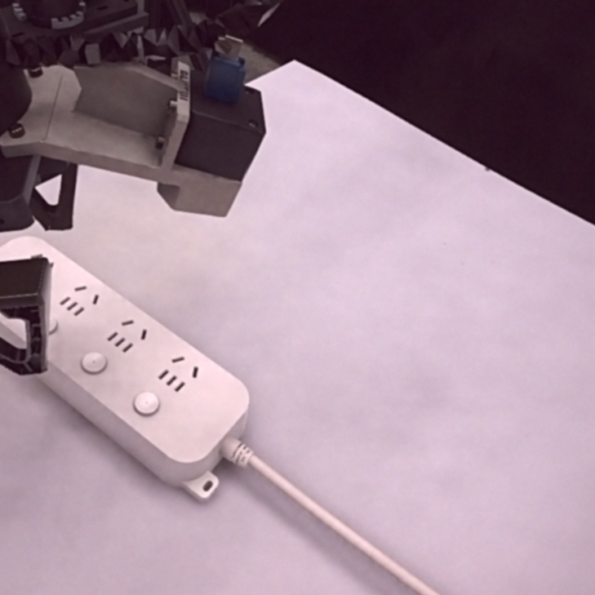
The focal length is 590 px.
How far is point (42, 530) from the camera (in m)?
0.32
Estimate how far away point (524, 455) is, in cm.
38.3
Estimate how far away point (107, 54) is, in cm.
20.5
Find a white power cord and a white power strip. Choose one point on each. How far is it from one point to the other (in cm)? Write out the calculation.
White power cord: at (415, 588), depth ≈ 30.1 cm
White power strip: at (202, 418), depth ≈ 33.8 cm
Offset across the image ≈ 13.6 cm
Depth offset = 33.8 - 30.1 = 3.7 cm
Straight-line distance = sqrt(offset across the image^2 + depth offset^2) = sqrt(13.6^2 + 3.7^2) = 14.1 cm
